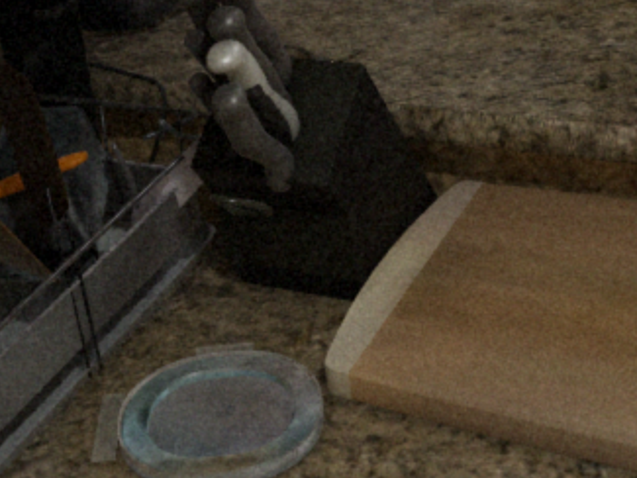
Which lies at the greater depth: the wooden cutting board at column 489, row 275 or point column 6, row 85? Use a full sentence. -> Of the wooden cutting board at column 489, row 275 and point column 6, row 85, the more distant from the viewpoint is the wooden cutting board at column 489, row 275.
The kitchen knife at column 226, row 108 is how far from the camera? Use a full sentence. -> The z-distance from the camera to the kitchen knife at column 226, row 108 is 94.2 cm.
Give me the depth of point column 577, row 220. Use a full sentence. -> Measured from the camera, point column 577, row 220 is 117.5 cm away.
How far is point column 95, row 253 from where the picture was taken? Use a full sentence. -> Seen from the camera, point column 95, row 253 lies at a depth of 112.1 cm.
